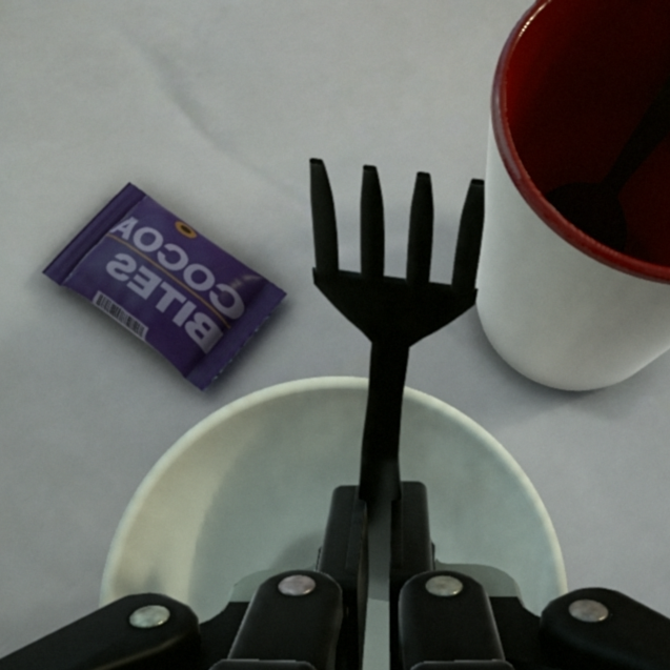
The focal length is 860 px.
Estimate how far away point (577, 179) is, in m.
0.282
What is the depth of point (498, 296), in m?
0.251
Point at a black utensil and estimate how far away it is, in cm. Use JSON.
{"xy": [398, 323], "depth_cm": 12.0}
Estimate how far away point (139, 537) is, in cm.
16.3
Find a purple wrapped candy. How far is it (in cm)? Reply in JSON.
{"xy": [193, 306], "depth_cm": 27.5}
